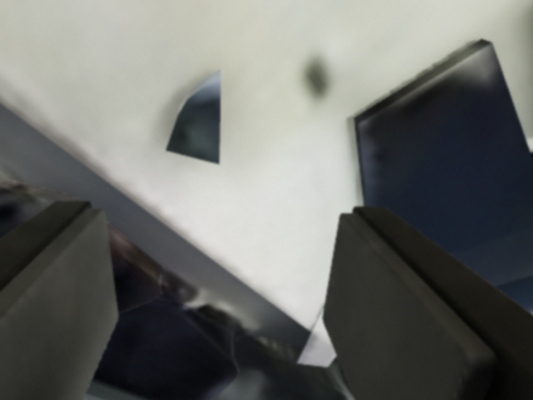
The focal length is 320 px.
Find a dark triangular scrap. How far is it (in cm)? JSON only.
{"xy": [202, 106], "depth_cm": 9.9}
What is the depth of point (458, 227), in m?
0.132
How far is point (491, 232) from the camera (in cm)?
13.4
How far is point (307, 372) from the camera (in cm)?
98.4
